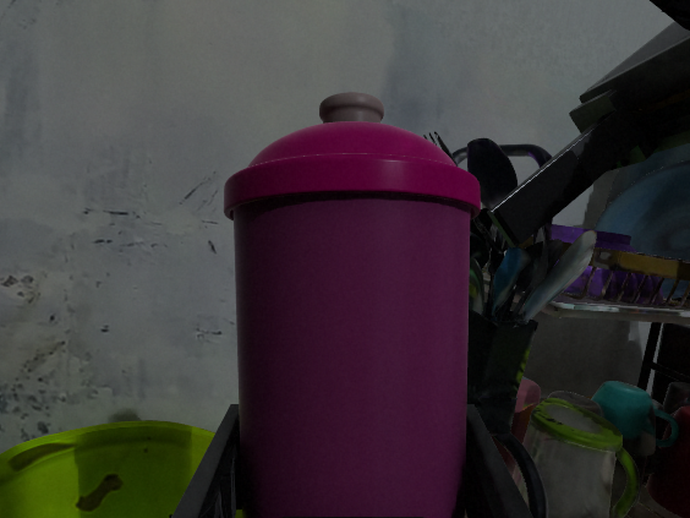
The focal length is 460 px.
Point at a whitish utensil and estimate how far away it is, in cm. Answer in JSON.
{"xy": [557, 284], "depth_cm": 32.4}
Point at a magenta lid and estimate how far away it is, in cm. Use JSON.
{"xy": [291, 165], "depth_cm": 11.0}
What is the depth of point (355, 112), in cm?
13.9
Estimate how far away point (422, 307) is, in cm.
11.3
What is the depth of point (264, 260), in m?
0.117
